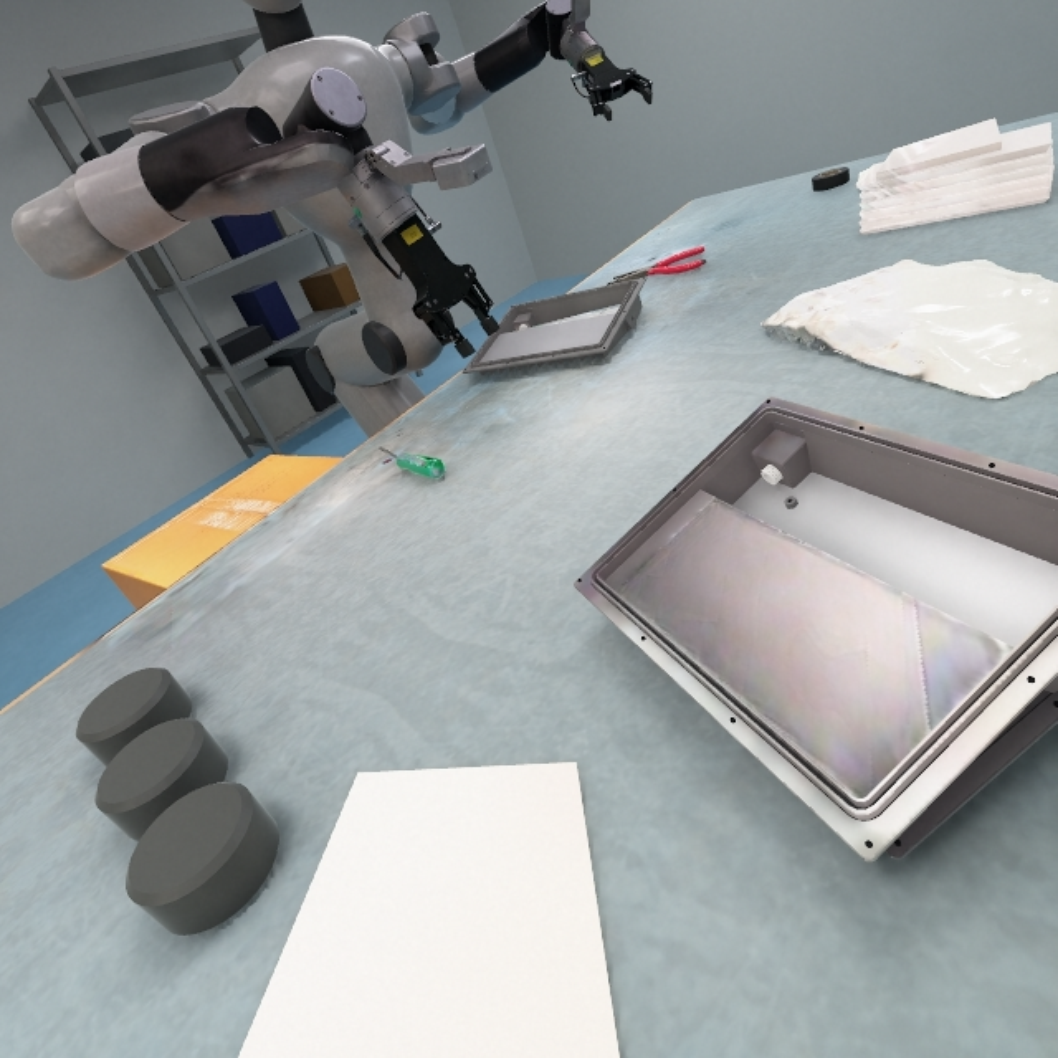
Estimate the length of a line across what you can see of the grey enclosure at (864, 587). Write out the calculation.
Real size ≈ 17.1 cm
Edges: (724, 728), (994, 458)
Size in pixels = √((994 − 724)² + (728 − 458)²) = 382 px
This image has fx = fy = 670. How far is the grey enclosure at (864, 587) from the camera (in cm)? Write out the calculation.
Depth = focal length × real size ÷ size in pixels = 670 × 17.1 ÷ 382 = 30.0 cm
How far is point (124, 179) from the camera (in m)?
0.699
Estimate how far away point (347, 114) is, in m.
0.656
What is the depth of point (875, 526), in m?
0.352
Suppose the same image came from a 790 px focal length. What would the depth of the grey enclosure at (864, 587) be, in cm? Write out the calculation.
Depth = focal length × real size ÷ size in pixels = 790 × 17.1 ÷ 382 = 35.4 cm
